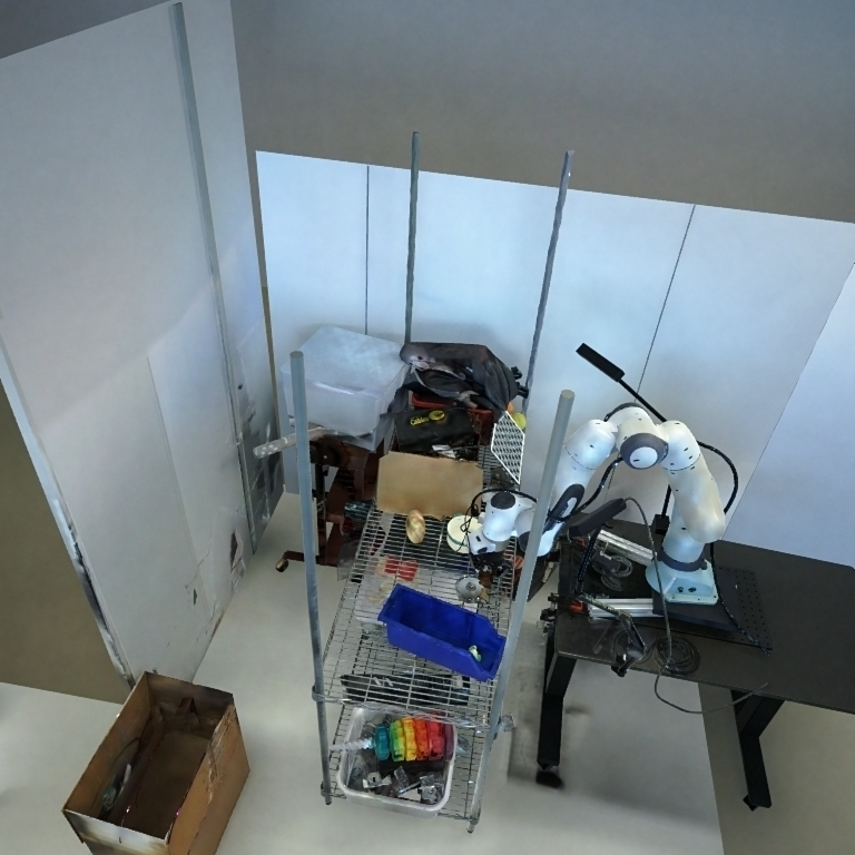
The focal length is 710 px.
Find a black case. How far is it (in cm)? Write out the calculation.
Position in the image: (409, 428)
Edge pixels: (396, 434), (470, 421)
Span in pixels = √((470 - 396)² + (434 - 421)²) = 75 px
Real span ≈ 26.8 cm
Distance from the camera = focal length × real span / span in pixels = 710 × 26.8 / 75 = 253.7 cm
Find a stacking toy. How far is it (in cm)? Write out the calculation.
Position in the image: (402, 736)
Edge pixels: (391, 722), (391, 758)
Span in pixels = 758 - 722 = 36 px
Real span ≈ 11.5 cm
Distance from the camera = focal length × real span / span in pixels = 710 × 11.5 / 36 = 226.8 cm
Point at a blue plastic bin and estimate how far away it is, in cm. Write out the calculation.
Position in the image: (453, 637)
Edge pixels: (430, 661), (453, 604)
Span in pixels = √((453 - 430)² + (661 - 604)²) = 61 px
Real span ≈ 17.5 cm
Distance from the camera = focal length × real span / span in pixels = 710 × 17.5 / 61 = 203.7 cm
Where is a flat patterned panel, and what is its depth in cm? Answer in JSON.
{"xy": [502, 434], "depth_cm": 272.3}
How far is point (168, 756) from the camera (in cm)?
238.4
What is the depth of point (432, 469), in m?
2.484
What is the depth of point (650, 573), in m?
2.215
